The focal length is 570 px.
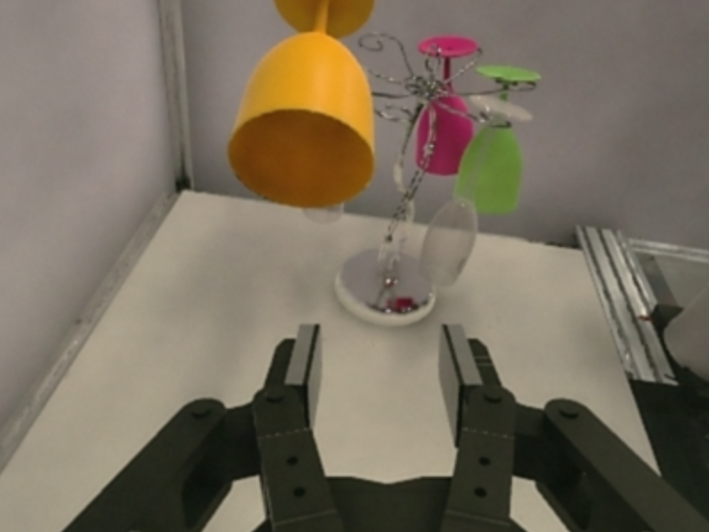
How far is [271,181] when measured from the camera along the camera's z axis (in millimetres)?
357

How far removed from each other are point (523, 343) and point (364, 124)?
0.579 metres

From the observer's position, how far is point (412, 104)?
0.936 meters

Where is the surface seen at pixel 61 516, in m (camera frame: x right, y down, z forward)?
(-0.280, 0.238, 0.570)

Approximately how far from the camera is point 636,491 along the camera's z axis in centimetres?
12.3

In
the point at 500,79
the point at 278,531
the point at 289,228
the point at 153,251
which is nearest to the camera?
the point at 278,531

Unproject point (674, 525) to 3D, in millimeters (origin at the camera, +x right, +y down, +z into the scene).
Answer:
(63, 51, 115)

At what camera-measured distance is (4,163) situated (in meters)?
0.584

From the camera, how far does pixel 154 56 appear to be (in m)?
0.897

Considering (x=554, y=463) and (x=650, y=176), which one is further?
(x=650, y=176)

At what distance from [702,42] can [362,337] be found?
2.197 feet

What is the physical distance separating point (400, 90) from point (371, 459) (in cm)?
57.7

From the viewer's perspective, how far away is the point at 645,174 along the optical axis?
973 millimetres

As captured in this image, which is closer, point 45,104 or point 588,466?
point 588,466

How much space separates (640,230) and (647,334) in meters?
0.274

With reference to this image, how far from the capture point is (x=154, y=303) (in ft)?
2.590

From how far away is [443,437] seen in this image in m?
0.678
